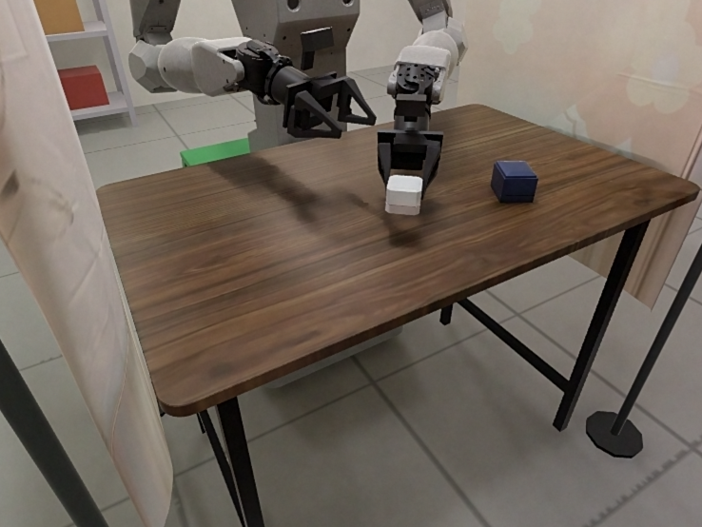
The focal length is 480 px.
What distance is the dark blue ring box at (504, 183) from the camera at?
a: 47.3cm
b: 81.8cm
b

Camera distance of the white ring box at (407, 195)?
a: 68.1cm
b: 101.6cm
a

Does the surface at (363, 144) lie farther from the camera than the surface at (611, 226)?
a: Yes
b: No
a

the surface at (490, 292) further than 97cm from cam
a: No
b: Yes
b

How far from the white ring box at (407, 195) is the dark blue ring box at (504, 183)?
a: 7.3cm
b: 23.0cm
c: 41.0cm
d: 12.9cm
b

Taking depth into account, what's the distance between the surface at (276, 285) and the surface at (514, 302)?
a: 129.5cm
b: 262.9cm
a

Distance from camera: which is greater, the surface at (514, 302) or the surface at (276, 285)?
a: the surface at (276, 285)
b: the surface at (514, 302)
b

